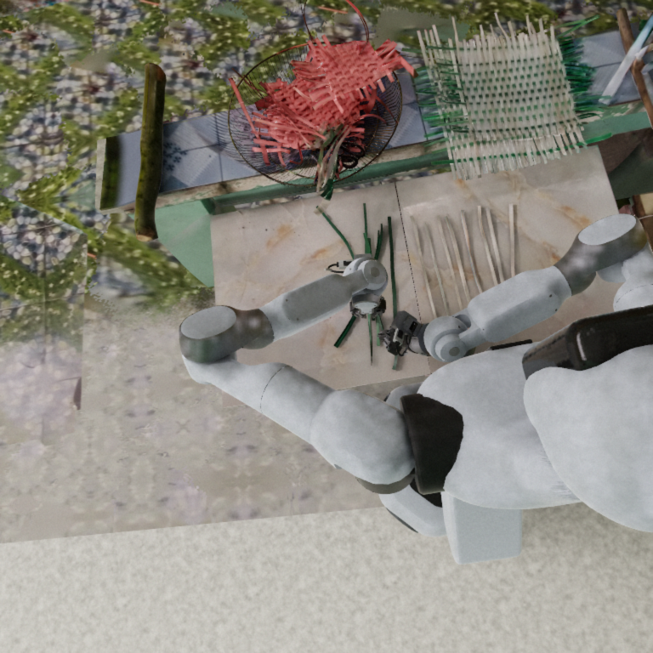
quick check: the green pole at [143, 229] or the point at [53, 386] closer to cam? the green pole at [143, 229]
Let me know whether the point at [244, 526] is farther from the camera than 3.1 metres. no
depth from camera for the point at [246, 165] around 1.24 metres
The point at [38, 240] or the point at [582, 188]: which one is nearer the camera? the point at [582, 188]
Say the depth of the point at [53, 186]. around 2.18 metres
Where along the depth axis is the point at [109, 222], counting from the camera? around 2.10 metres
